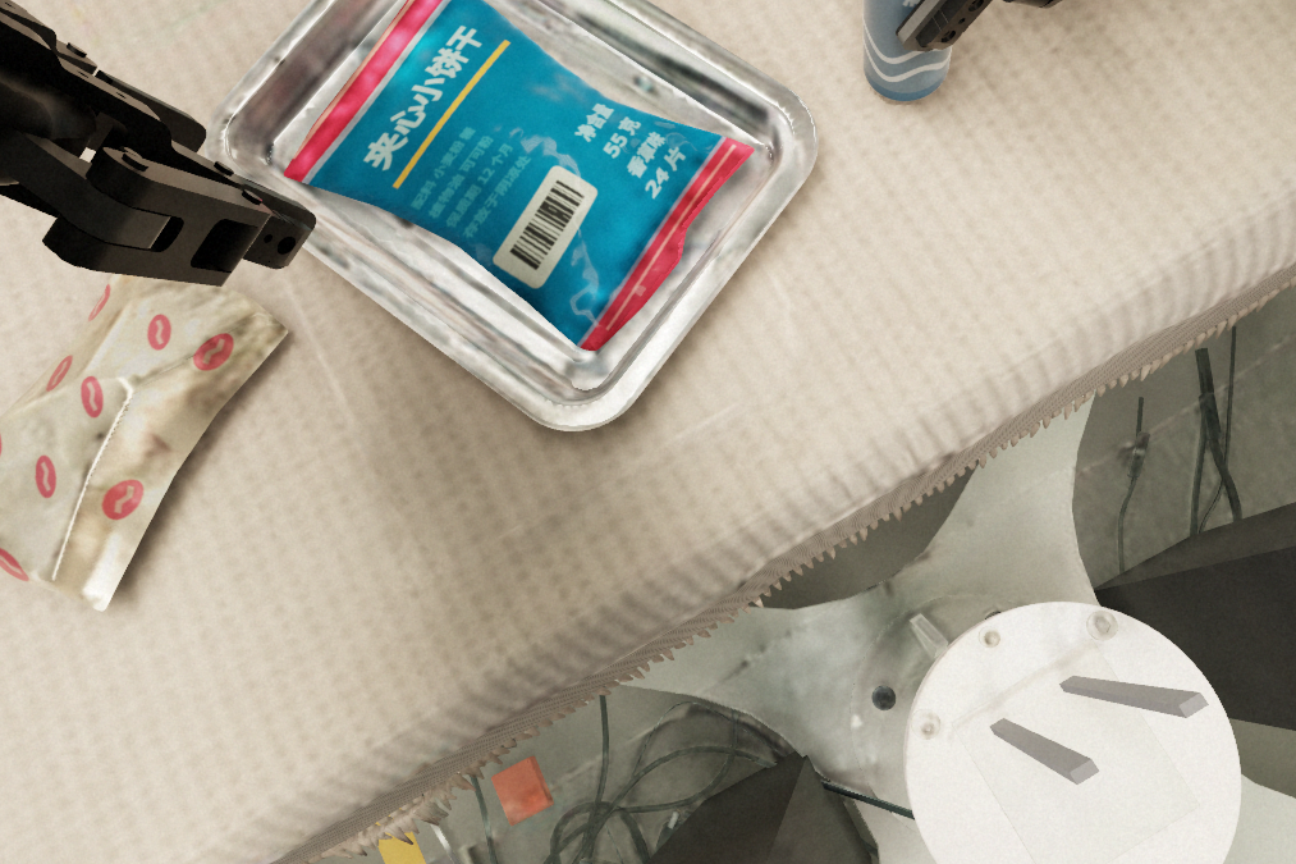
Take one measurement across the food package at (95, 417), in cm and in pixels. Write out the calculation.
Real span ≈ 7.3 cm
Edge pixels: (37, 379), (176, 470)
Apparent span = √((176 - 37)² + (470 - 379)²) = 166 px
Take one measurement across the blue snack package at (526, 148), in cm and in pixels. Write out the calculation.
Real span ≈ 9.6 cm
Edge pixels: (466, 253), (571, 71)
Apparent span = √((571 - 466)² + (253 - 71)²) = 210 px
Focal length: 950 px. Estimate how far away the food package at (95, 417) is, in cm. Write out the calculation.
Depth = focal length · real span / apparent span = 950 · 7.3 / 166 = 41.8 cm
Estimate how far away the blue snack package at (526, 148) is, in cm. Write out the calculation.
Depth = focal length · real span / apparent span = 950 · 9.6 / 210 = 43.4 cm
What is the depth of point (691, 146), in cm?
42.8
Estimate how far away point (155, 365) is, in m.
0.411
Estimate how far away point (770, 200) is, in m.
0.420
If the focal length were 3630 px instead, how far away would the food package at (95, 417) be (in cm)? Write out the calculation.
Depth = focal length · real span / apparent span = 3630 · 7.3 / 166 = 159.6 cm
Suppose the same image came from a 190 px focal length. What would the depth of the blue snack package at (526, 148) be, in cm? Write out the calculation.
Depth = focal length · real span / apparent span = 190 · 9.6 / 210 = 8.7 cm
